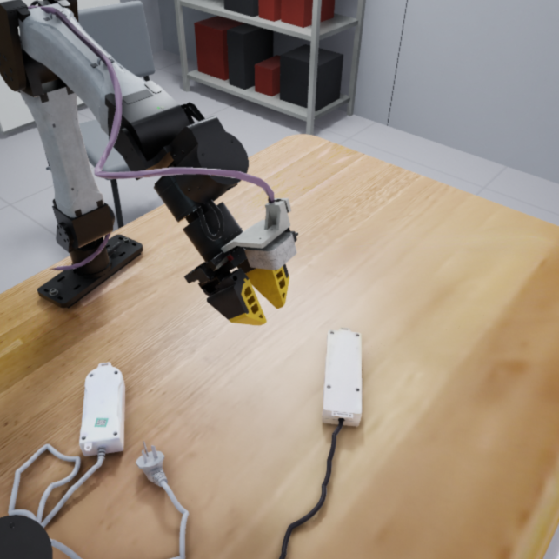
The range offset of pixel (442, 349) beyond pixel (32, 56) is 19.3cm.
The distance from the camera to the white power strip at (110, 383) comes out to 75.9cm.
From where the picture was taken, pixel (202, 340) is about 87.1cm away.
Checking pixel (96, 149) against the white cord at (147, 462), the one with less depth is the white cord at (147, 462).
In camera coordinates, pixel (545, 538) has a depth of 63.5cm.
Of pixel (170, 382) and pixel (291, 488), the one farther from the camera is pixel (170, 382).
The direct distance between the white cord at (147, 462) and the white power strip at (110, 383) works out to 14.0cm.
